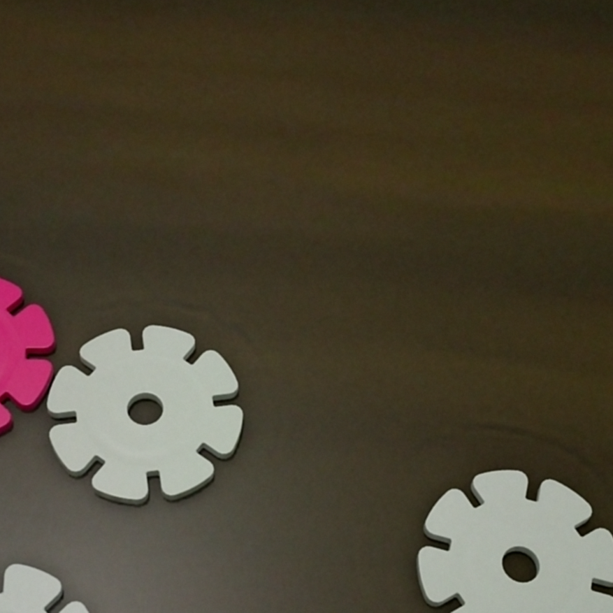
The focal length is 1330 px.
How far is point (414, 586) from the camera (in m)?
0.21
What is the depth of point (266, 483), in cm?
21.5
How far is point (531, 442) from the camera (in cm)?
22.2
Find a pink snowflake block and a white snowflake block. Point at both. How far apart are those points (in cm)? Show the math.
Pink snowflake block: at (28, 378), depth ≈ 22.0 cm
White snowflake block: at (172, 435), depth ≈ 21.5 cm
Difference in the image plane ≈ 2.6 cm
Depth difference = 22.0 - 21.5 = 0.5 cm
Straight-line distance = √(difference in the image plane² + depth difference²) = √(2.6² + 0.5²) = 2.6 cm
